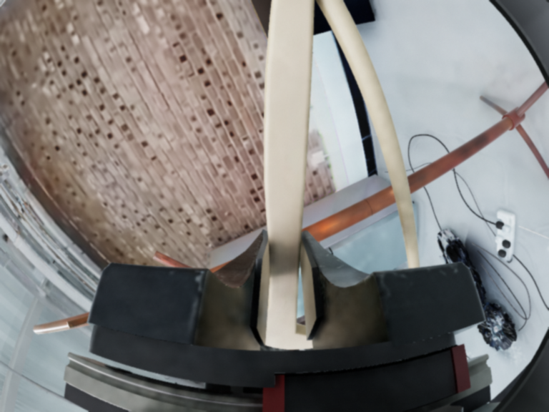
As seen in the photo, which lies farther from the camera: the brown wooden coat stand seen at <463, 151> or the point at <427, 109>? point at <427, 109>
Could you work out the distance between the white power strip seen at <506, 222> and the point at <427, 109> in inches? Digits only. 24.6
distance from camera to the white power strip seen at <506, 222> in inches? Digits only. 25.5
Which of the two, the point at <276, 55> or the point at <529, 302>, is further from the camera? point at <529, 302>
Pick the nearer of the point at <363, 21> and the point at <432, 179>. point at <432, 179>
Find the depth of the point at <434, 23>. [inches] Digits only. 22.7
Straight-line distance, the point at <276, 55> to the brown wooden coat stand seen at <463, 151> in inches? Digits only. 19.6
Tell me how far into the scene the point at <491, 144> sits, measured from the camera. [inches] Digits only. 24.8
